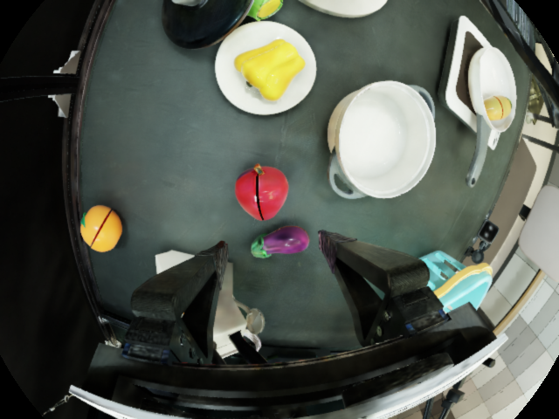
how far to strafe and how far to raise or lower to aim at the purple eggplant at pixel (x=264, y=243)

0.2 inches left; 2.6 inches down

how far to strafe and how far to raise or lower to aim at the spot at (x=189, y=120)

3.1 inches left; 2.9 inches up

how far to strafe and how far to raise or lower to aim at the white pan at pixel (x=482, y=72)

11.6 inches right; 7.1 inches up

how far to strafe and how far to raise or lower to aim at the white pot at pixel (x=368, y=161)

4.8 inches right; 1.0 inches up

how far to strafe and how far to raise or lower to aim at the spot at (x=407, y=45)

6.8 inches right; 7.1 inches up

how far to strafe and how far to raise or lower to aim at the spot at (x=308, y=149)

1.9 inches right; 1.4 inches up

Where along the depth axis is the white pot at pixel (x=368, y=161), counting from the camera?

approx. 9.5 inches

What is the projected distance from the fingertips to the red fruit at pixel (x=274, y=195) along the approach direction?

approx. 2.4 inches

